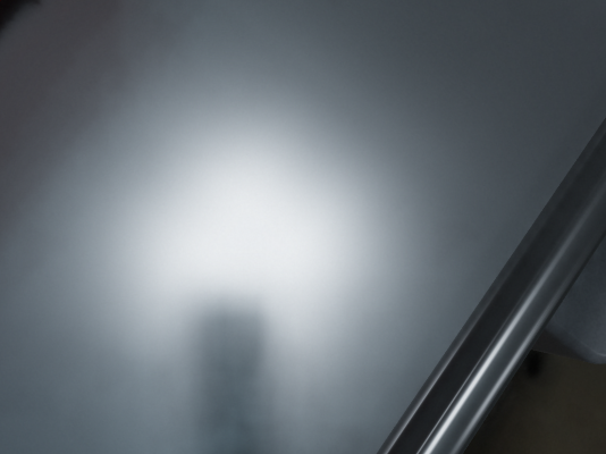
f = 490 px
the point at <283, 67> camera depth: 27.0 centimetres
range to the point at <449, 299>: 26.8 centimetres
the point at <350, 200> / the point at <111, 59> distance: 14.6 centimetres
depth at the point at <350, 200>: 26.7 centimetres
